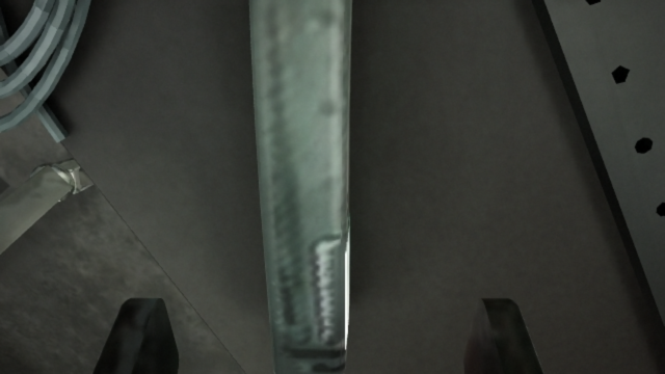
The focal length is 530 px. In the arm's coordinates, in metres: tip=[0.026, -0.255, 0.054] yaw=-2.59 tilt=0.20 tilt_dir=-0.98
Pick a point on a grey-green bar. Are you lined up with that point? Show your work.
Grey-green bar: pixel (298, 218)
Going straight down, the gripper lands at: (324, 212)
Error right in the picture ≈ -0.007 m
Error up in the picture ≈ -0.002 m
Picture right, in the arm's axes = (cos(yaw), sin(yaw)) = (cos(-2.59), sin(-2.59)) = (-0.852, -0.524)
Picture up, in the arm's axes = (-sin(yaw), cos(yaw)) = (0.524, -0.852)
Move = error right * picture right + error up * picture up = -0.007 * (-0.852, -0.524) + (-0.002) * (0.524, -0.852) = (0.005, 0.005) m
New position = tip + move = (0.026, -0.255) + (0.005, 0.005) = (0.031, -0.250) m
Length of the move = sqrt(0.005^2 + 0.005^2) = 0.007 m
Lined up (within 0.02 m)? 0.007 < 0.02, so yes
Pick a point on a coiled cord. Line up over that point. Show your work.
Coiled cord: pixel (58, 18)
Going straight down, the gripper lands at: (324, 212)
Error right in the picture ≈ -0.073 m
Error up in the picture ≈ 0.048 m
Picture right, in the arm's axes = (cos(yaw), sin(yaw)) = (cos(-2.59), sin(-2.59)) = (-0.852, -0.524)
Picture up, in the arm's axes = (-sin(yaw), cos(yaw)) = (0.524, -0.852)
Move = error right * picture right + error up * picture up = -0.073 * (-0.852, -0.524) + 0.048 * (0.524, -0.852) = (0.087, -0.003) m
New position = tip + move = (0.026, -0.255) + (0.087, -0.003) = (0.113, -0.258) m
Length of the move = sqrt(0.087^2 + (-0.003)^2) = 0.087 m
Lined up before the move (within 0.02 m)? 0.087 >= 0.02, so no
